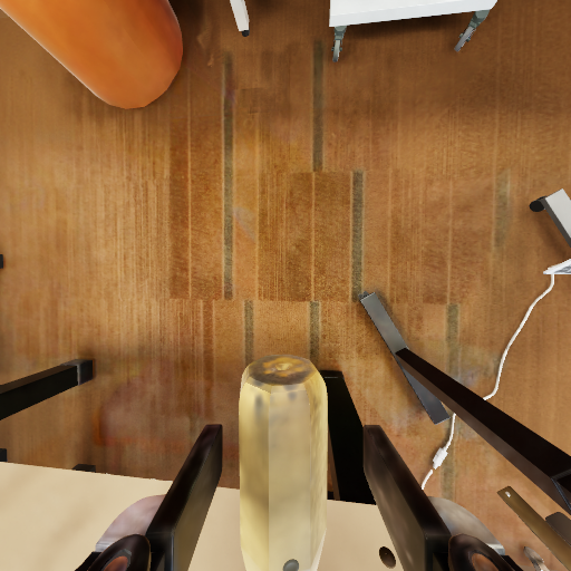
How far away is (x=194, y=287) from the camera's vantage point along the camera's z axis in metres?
0.94

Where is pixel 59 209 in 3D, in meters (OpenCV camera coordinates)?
(-1.203, -0.407, 1.007)

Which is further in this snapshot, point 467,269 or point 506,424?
point 467,269

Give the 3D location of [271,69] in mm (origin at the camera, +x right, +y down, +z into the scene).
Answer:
(-65, -1000, 877)

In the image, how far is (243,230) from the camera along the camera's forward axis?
35.76 inches

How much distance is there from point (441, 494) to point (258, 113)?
6.327 feet

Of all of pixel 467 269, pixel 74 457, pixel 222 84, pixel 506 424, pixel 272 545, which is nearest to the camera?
pixel 272 545

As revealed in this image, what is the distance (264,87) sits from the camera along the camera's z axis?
0.88 meters

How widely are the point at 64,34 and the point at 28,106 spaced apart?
0.71 m

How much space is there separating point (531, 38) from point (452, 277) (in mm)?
1007

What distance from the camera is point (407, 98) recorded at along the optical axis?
821 millimetres

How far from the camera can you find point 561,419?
79.0cm

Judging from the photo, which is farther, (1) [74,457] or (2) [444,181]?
(1) [74,457]

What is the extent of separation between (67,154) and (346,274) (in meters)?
1.57

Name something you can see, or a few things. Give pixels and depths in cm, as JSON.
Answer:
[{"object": "clamp", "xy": [555, 532], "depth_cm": 20.3}, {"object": "foosball rod", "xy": [268, 429], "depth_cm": 6.1}]

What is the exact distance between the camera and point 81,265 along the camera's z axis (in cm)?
100.2

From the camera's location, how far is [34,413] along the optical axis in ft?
3.46

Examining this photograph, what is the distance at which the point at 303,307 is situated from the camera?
0.89 meters
